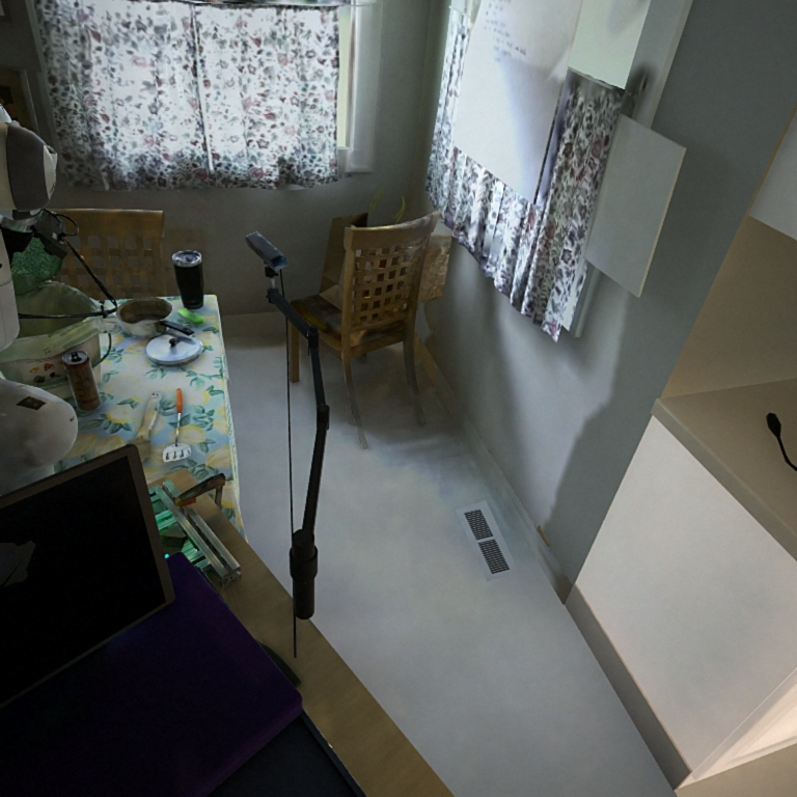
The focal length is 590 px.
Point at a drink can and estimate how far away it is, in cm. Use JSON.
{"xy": [73, 364], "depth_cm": 140.5}
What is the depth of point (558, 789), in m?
1.60
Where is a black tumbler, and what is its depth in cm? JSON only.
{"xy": [186, 276], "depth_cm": 183.5}
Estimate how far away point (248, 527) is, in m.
2.20
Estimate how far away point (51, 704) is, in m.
0.67
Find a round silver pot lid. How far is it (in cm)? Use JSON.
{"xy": [182, 349], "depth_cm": 170.4}
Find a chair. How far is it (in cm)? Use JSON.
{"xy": [335, 328], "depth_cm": 250.3}
